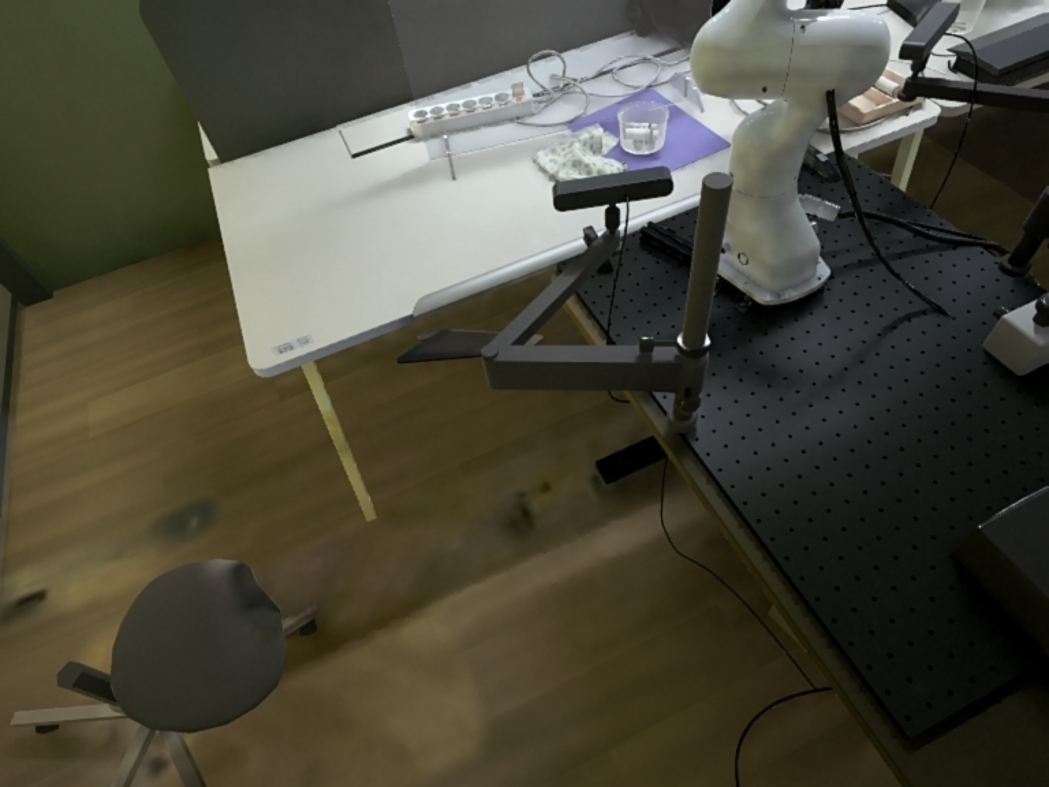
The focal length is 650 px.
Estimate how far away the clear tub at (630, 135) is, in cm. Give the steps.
Physical span ≈ 10.2 cm
Edges: (620, 127), (666, 127)
Apparent span = 666 - 620 = 46 px
Distance = focal length × physical span / apparent span = 650 × 10.2 / 46 = 144.1 cm
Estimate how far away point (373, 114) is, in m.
1.728
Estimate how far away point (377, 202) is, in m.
1.491
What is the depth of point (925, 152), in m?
2.511
